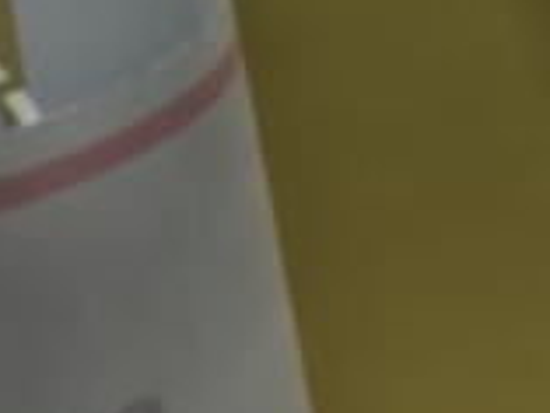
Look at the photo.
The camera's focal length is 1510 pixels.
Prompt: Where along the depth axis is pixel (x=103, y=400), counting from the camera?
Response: 14 centimetres

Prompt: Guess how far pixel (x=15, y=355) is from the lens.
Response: 13 centimetres

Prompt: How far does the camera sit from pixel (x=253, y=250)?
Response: 15 centimetres

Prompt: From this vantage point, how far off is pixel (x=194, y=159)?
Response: 14 centimetres

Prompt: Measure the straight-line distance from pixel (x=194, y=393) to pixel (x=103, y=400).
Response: 1 centimetre

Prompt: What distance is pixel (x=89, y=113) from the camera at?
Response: 13 centimetres

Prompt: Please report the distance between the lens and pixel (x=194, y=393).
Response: 14 centimetres

